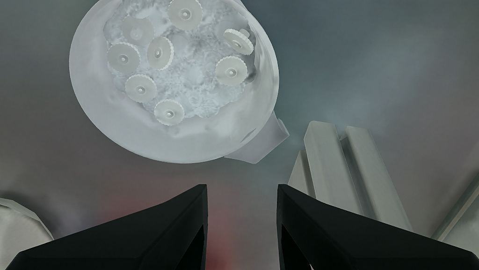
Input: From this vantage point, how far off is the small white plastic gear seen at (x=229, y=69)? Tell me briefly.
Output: It's roughly 20 centimeters from the lens.
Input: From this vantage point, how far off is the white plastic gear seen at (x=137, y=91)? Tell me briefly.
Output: It's roughly 21 centimeters from the lens.
